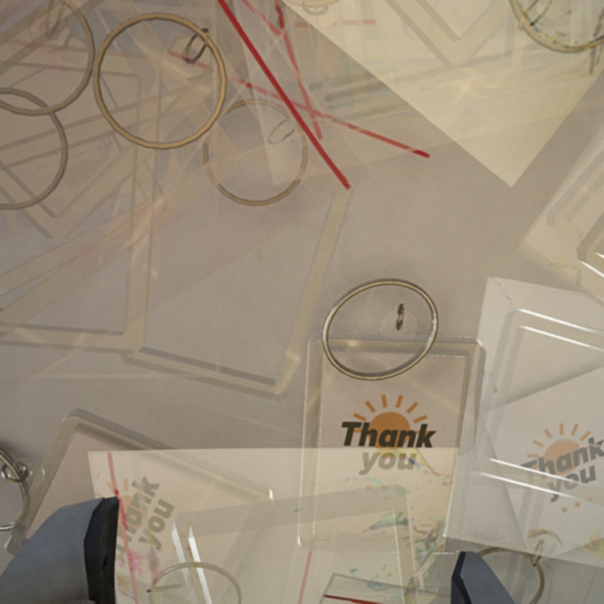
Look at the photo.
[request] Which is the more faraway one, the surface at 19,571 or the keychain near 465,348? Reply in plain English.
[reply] Between the keychain near 465,348 and the surface at 19,571, the one that lies farther from the camera is the keychain near 465,348.
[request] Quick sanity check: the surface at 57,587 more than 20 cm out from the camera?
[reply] no
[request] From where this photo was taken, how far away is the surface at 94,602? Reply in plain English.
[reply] From the viewpoint of this photo, the surface at 94,602 is 13 cm away.
